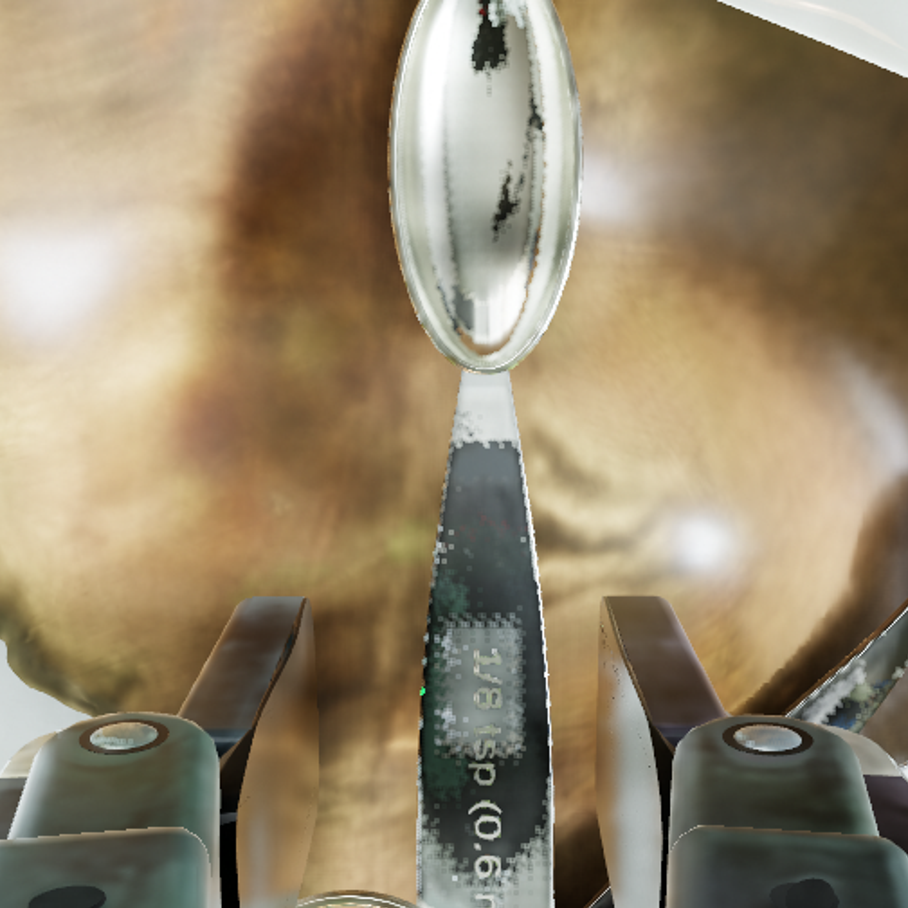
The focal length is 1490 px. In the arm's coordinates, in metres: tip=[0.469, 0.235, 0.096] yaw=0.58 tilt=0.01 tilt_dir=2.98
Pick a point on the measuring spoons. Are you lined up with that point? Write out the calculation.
Measuring spoons: pixel (463, 134)
Spot straight below the gripper: (455, 674)
Offset right in the image ≈ 0.001 m
Offset up in the image ≈ 0.053 m
Image right, in the arm's axes = (cos(yaw), sin(yaw)) = (cos(0.58), sin(0.58)) = (0.836, 0.548)
Image up, in the arm's axes = (-sin(yaw), cos(yaw)) = (-0.548, 0.836)
Move = offset right · image right + offset up · image up = 0.001 · (0.836, 0.548) + 0.053 · (-0.548, 0.836) = (-0.028, 0.045) m
Goal = tip + move = (0.469, 0.235) + (-0.028, 0.045) = (0.441, 0.280) m
Length of the move = √((-0.028)² + 0.045²) = 0.053 m
Lined up (within 0.02 m)? 0.053 ≥ 0.02, so no
